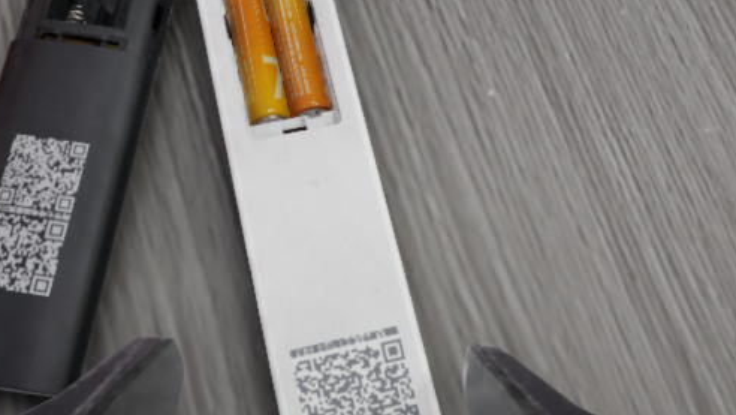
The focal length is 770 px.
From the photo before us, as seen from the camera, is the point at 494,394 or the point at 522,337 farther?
the point at 522,337

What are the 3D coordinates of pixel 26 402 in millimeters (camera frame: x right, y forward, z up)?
(-84, 189, -48)

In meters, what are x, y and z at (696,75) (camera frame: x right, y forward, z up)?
(0.096, 0.225, 0.038)

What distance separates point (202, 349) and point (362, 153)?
6.4 cm

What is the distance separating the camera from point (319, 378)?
0.17m

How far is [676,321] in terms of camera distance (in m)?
0.20

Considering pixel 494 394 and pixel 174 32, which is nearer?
pixel 494 394

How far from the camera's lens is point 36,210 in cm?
18.9

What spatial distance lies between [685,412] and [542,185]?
0.226ft

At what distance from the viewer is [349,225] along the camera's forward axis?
0.18 metres

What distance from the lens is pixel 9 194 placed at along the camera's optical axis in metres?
0.19

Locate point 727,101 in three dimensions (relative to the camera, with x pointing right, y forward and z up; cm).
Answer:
(10.4, 22.3, 3.1)

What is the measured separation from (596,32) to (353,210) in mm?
98

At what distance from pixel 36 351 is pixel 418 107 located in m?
0.12

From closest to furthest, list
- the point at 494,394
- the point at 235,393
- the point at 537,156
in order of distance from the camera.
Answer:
the point at 494,394, the point at 235,393, the point at 537,156

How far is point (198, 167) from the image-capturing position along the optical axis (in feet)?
0.69

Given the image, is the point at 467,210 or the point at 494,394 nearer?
the point at 494,394

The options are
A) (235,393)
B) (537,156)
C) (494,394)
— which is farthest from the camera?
(537,156)

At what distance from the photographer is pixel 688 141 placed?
218 mm

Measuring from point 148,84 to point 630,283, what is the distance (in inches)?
5.48

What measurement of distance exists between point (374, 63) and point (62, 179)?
0.299ft

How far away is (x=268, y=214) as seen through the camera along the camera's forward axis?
184mm

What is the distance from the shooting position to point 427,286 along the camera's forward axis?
0.20 meters
